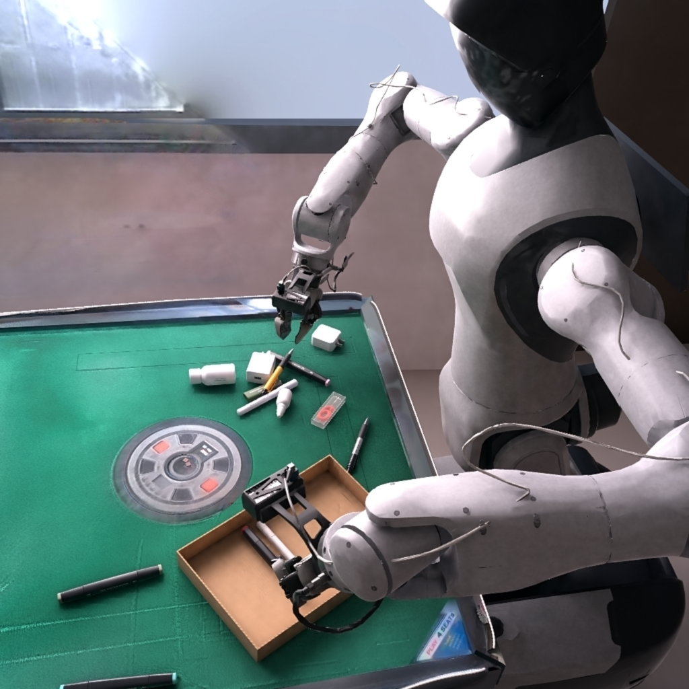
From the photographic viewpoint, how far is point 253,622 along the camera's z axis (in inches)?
42.46

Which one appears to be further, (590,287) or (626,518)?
(590,287)

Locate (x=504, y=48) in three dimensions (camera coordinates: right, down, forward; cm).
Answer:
(18.7, -34.7, 84.3)

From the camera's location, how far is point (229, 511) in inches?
48.29

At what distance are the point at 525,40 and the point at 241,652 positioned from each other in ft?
2.961

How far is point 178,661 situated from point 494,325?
2.189ft

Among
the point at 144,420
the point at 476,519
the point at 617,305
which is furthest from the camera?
the point at 144,420

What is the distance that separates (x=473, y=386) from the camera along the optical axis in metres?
1.229

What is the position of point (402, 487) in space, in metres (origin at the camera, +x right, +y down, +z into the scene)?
(0.054, 0.133, 0.671)

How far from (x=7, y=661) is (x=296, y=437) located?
1.921 ft

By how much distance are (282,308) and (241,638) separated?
1.891 feet

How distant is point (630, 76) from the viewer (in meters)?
2.075

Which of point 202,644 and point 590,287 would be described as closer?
point 590,287

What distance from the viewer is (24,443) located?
1.297 metres

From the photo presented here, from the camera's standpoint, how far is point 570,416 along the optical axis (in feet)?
4.334

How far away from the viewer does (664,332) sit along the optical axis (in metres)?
0.796

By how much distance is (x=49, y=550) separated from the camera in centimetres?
114.1
